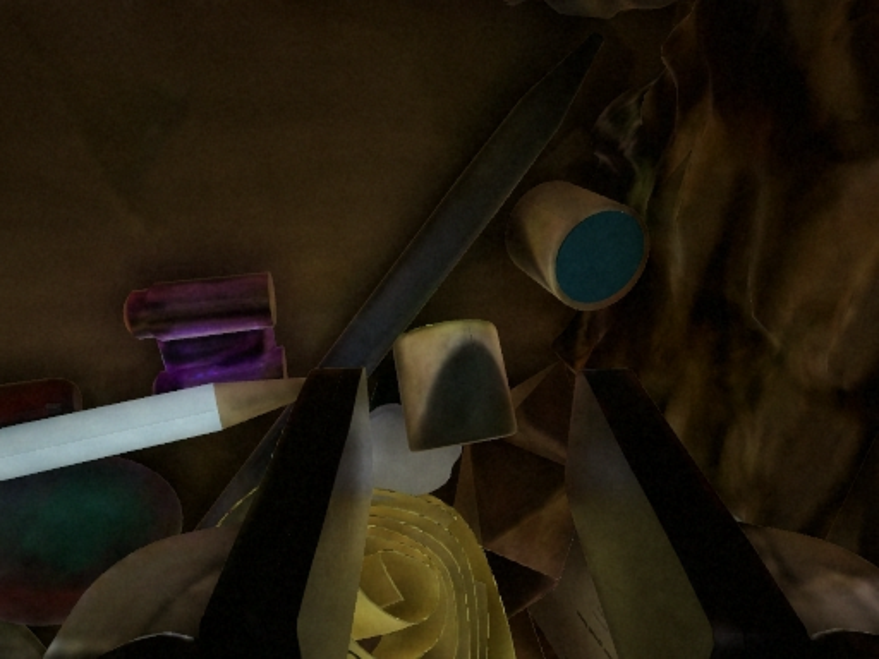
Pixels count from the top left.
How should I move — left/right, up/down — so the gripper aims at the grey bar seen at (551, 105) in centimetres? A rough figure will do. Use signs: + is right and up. (1, 4)
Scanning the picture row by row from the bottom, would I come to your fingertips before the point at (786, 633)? no
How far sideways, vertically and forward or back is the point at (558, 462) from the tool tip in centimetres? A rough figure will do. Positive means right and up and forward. (2, -3, 2)
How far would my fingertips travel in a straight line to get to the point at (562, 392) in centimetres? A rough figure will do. 4
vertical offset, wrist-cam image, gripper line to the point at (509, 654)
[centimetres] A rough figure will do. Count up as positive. -6
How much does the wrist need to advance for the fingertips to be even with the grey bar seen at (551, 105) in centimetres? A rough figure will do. 3
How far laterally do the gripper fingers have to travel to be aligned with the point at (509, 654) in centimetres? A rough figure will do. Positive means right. 1
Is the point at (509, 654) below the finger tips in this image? yes
